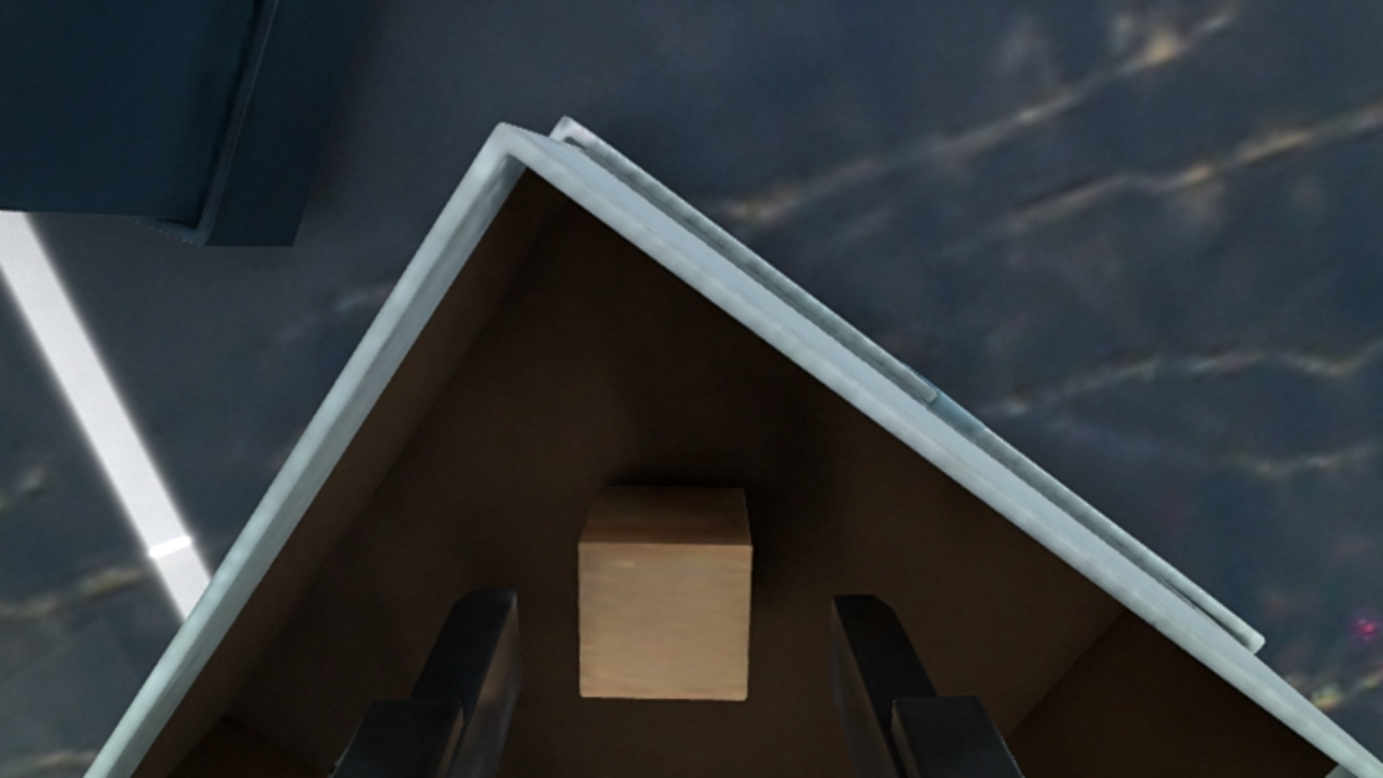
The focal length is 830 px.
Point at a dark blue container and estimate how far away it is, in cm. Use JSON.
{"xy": [244, 195], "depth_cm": 13.5}
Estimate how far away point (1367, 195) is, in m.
0.164
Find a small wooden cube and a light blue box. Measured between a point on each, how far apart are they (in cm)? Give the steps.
Small wooden cube: pixel (634, 640), depth: about 14.3 cm
Light blue box: pixel (634, 175), depth: about 13.1 cm
Offset in the image plane: about 7.7 cm
Depth offset = 14.3 - 13.1 = 1.2 cm
Straight-line distance = sqrt(offset in the image plane^2 + depth offset^2) = sqrt(7.7^2 + 1.2^2) = 7.8 cm
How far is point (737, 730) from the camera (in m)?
0.180
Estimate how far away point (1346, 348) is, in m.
0.170
